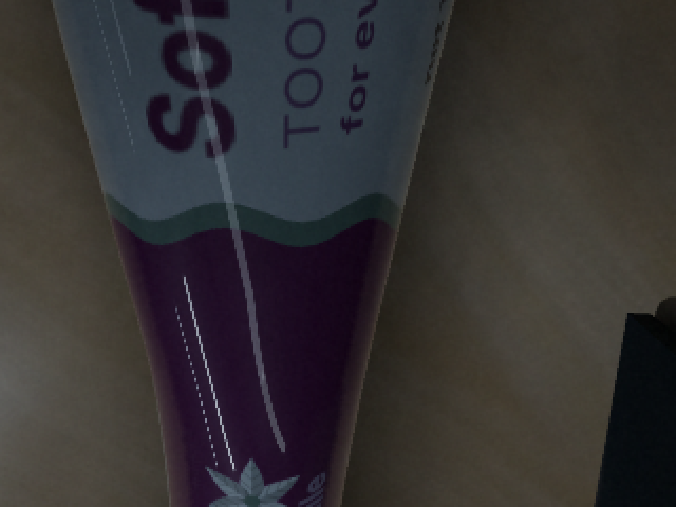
> Is point column 565, row 34 nearer to the camera than point column 381, row 34, or the other way round?
point column 381, row 34
> I'd like to know which is nearer the camera: point column 201, row 70 or point column 72, row 503.
point column 201, row 70
> Depth reading at point column 28, row 332? In cm, please. Leave out the unit.
12.5
> i need the depth for point column 622, row 491
In cm, please. Leave out the unit.
7.5
> Estimate depth: point column 165, row 5. In cm, please. Leave out the unit.
6.9
> distance from point column 72, row 503 to point column 565, row 34? In cm, please. Leave out the unit.
11.4
